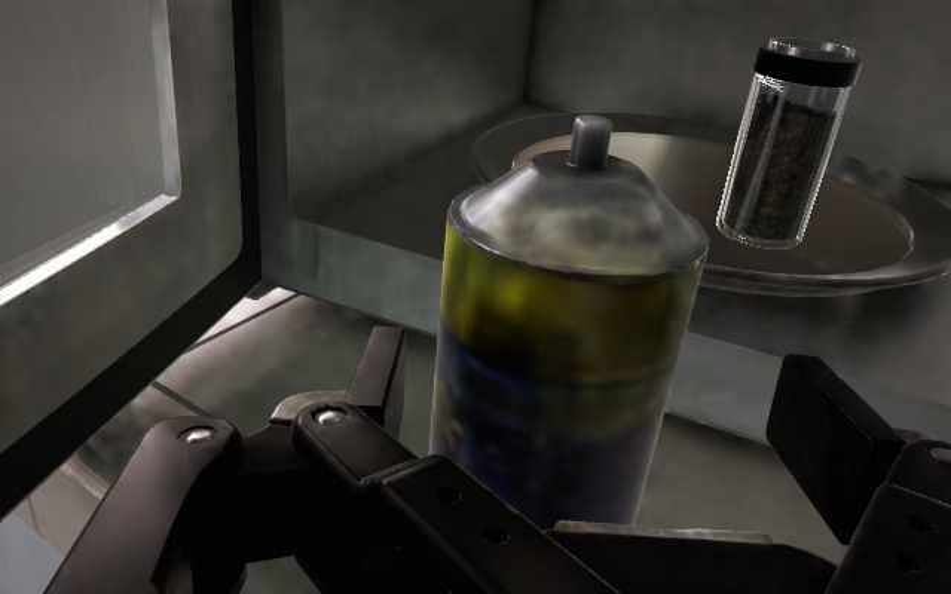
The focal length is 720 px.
What advance is still needed to bring the fingertips level with the jar at pixel (x=780, y=181)?
18.1 centimeters
What advance is still needed to bring the fingertips level with the point at (x=251, y=409)?
12.4 centimeters
What advance is still needed to bring the fingertips level with the point at (x=239, y=9)?
18.0 centimeters
What advance is still needed to bring the fingertips level with the point at (x=271, y=383)?
14.3 centimeters
Identify whether the jar at pixel (x=780, y=181) is left or right of the gripper in the image.
right
For alignment with the point at (x=239, y=9), what lateral step should the arm take?
left: 12.8 centimeters
Based on the wrist camera, what up or down move of the end effector aligns it with the jar at pixel (x=780, y=181)?
up: 0.5 centimeters
How should I move — left/right, up/down — so the gripper aims at the point at (x=271, y=383)?
left: 12.1 centimeters, down: 8.1 centimeters
